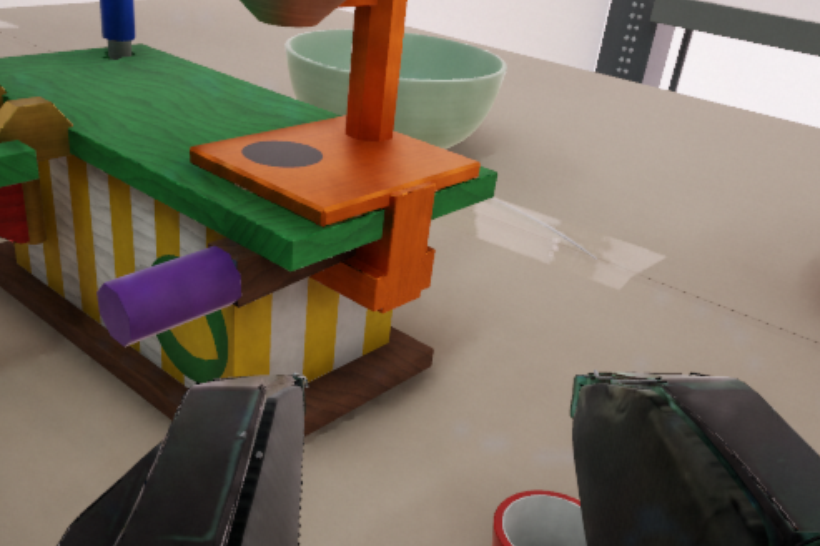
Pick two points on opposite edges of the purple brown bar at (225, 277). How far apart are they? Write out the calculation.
Physical size ≈ 1.7 cm
Endpoints: (212, 241), (236, 306)
Apparent size = √((236 - 212)² + (306 - 241)²) = 69 px
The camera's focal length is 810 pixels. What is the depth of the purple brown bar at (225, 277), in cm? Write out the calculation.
Depth = focal length × physical size / apparent size = 810 × 1.7 / 69 = 20.0 cm
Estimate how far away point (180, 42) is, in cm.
70.7
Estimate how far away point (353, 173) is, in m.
0.21
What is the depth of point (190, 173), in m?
0.21
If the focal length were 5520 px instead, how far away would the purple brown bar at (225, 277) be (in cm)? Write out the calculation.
Depth = focal length × physical size / apparent size = 5520 × 1.7 / 69 = 136.0 cm
